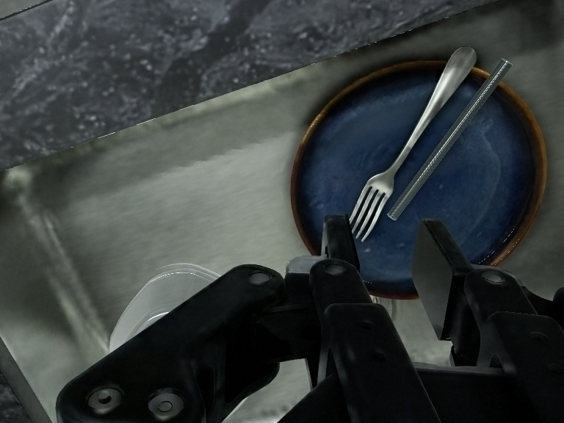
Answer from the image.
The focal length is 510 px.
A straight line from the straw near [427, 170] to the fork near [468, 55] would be 99 millimeters long.
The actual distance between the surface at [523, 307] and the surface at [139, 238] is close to 435 millimeters.
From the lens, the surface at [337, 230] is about 152 millimeters away.
